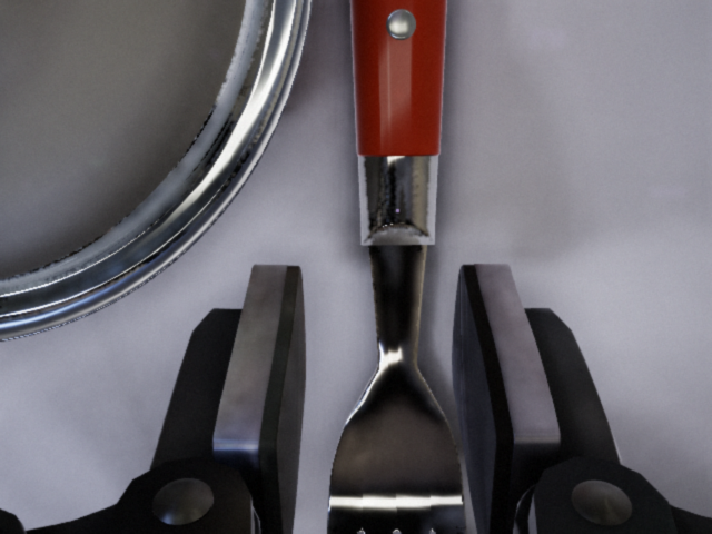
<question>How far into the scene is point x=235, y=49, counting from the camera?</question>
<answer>~9.0 centimeters</answer>
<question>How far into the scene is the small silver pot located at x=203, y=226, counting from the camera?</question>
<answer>~9.8 centimeters</answer>
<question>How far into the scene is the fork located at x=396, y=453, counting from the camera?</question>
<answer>~14.0 centimeters</answer>
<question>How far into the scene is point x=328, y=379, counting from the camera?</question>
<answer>~14.1 centimeters</answer>
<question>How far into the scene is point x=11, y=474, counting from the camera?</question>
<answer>~14.5 centimeters</answer>
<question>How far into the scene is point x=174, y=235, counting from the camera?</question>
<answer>~9.8 centimeters</answer>
